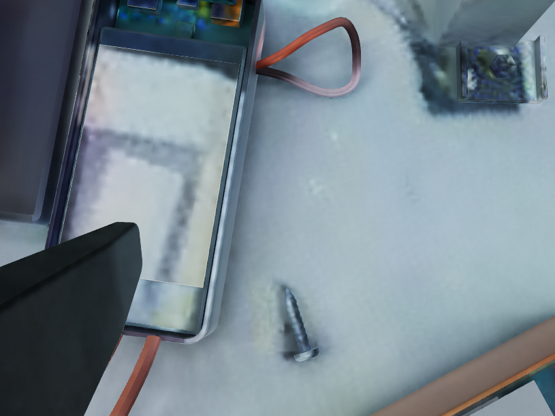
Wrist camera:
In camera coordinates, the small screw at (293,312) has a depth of 24.5 cm.
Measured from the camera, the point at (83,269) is 9.1 cm away.
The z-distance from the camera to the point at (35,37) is 25.6 cm.
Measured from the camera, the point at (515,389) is 20.1 cm away.
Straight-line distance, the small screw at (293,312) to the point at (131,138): 9.7 cm.
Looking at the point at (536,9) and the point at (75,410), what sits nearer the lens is the point at (75,410).
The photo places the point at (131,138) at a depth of 23.4 cm.
